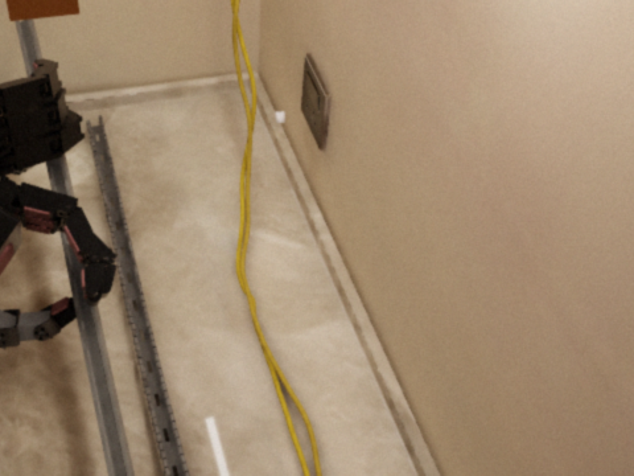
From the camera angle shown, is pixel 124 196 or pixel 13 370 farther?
pixel 124 196

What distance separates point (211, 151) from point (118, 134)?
0.148 meters

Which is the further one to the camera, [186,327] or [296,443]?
[186,327]

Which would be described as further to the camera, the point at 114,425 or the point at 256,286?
the point at 256,286

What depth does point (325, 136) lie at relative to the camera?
120.8 cm

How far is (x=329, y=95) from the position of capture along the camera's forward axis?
1.160 meters

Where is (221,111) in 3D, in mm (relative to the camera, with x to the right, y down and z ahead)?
(-152, -200, 1471)

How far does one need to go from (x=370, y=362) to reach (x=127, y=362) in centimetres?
29.4

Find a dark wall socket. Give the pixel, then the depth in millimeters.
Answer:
(317, 107), 1199 millimeters

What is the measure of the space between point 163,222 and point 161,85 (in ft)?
0.961

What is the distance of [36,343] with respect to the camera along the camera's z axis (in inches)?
44.35

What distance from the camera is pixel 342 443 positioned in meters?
1.054

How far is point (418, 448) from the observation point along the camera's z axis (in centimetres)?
103.4

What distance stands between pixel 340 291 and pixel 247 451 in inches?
10.35

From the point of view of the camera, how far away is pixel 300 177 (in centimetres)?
134.3

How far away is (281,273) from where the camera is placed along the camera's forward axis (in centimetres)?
123.4

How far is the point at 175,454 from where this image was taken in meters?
1.014

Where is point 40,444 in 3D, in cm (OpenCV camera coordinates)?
(-30.7, 22.9, 102.8)
